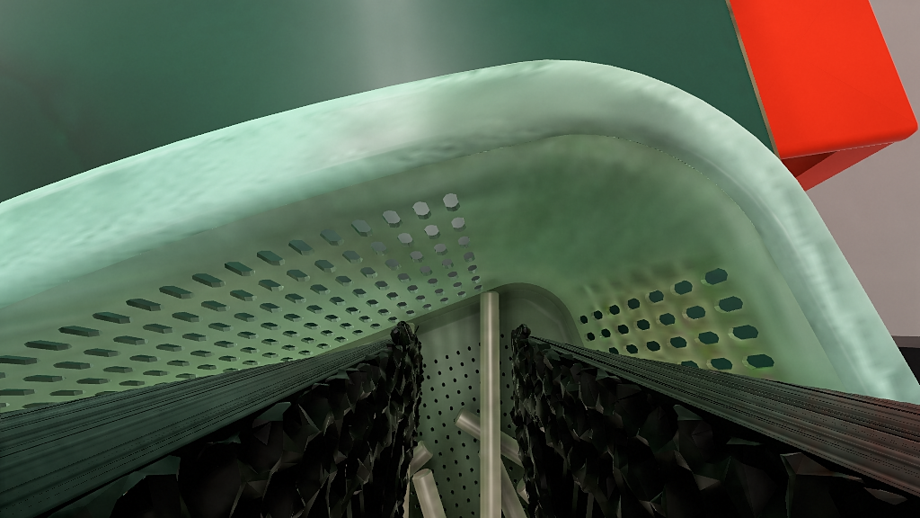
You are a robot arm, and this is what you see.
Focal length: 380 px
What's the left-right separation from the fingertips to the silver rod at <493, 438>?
0.9cm to the right.
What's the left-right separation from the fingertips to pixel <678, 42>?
9.1cm to the right.
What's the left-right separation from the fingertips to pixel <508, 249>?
1.2cm to the right.
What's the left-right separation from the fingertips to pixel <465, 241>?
0.1cm to the right.
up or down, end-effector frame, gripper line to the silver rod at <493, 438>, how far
3.3cm down.
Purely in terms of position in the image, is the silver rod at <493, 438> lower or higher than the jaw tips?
Lower.
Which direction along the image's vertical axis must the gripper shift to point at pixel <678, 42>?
Up.
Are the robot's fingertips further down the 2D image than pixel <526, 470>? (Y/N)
N.
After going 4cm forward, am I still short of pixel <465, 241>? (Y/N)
Y.
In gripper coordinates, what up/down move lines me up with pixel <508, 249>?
2.1cm up.
